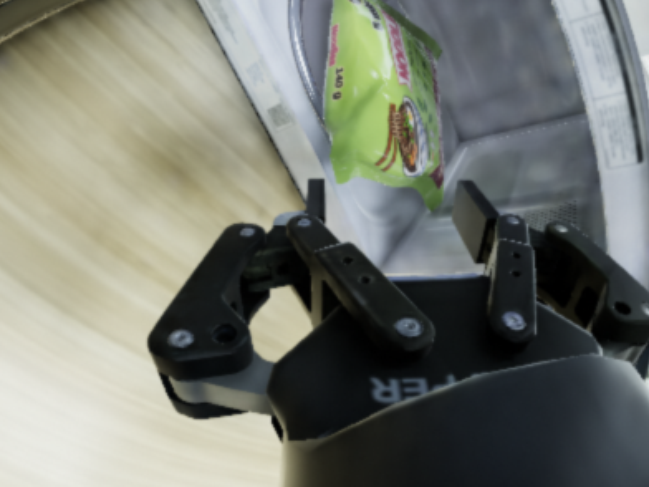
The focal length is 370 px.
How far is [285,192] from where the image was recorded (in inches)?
11.75

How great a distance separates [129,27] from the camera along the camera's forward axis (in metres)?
0.20

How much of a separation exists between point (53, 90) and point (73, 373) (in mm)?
171

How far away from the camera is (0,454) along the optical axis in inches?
5.27

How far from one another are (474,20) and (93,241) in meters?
0.44

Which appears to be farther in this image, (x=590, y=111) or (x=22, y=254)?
(x=22, y=254)

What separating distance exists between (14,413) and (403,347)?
0.22 metres

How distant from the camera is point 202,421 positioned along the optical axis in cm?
23.6

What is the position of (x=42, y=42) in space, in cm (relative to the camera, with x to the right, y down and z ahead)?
(-17.4, -11.7, 15.5)

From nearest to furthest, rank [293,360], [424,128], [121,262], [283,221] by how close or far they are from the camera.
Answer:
1. [293,360]
2. [283,221]
3. [121,262]
4. [424,128]

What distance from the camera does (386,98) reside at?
0.765ft

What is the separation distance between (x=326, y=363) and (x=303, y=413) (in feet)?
0.04

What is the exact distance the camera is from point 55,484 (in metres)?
0.15

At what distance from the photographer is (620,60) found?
113 millimetres

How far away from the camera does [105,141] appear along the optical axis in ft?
0.63

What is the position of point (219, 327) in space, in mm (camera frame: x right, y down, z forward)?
(-24, 20, 82)

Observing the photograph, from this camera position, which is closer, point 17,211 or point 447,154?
point 17,211
